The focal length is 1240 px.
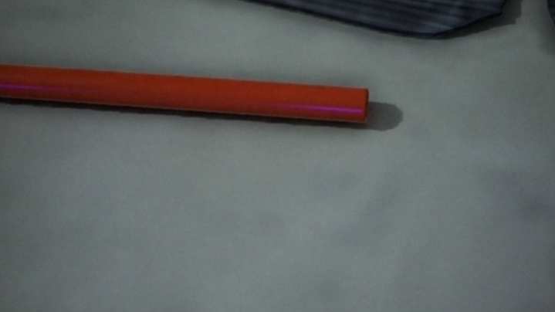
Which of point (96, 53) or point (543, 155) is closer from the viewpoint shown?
point (543, 155)

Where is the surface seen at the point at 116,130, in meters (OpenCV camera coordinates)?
(-0.040, -0.006, 0.312)

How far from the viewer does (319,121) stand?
310mm

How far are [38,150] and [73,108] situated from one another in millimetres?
15

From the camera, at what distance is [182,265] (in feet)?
0.947

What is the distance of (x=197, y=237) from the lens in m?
0.293

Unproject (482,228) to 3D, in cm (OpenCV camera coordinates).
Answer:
(4.8, 1.7, 29.0)

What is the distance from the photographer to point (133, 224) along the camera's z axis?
29.6 cm

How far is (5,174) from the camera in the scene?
30.6cm

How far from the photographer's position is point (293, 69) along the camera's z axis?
1.049 ft

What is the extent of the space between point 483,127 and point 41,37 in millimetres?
119

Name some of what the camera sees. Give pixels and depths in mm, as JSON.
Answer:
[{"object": "red straw", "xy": [148, 94], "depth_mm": 308}]

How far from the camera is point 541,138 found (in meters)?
0.303

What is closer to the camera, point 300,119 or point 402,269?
point 402,269

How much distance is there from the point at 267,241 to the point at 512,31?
0.289ft

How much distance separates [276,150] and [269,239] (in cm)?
2.5

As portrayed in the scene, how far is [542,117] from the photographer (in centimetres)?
30.7

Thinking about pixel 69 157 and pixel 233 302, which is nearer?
pixel 233 302
